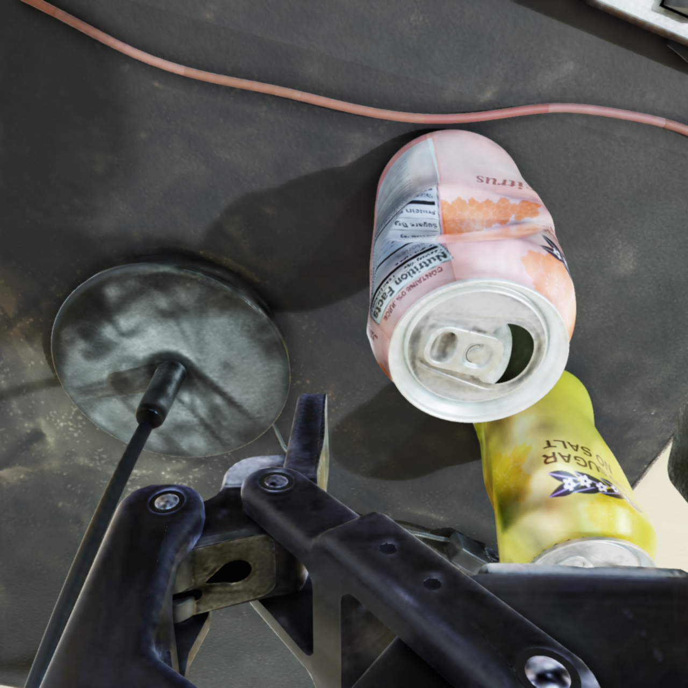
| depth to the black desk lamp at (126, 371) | 32.2 cm. |
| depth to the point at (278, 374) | 32.0 cm. |
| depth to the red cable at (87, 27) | 24.8 cm. |
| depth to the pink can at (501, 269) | 17.9 cm. |
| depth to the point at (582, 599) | 8.8 cm. |
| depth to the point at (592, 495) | 25.0 cm. |
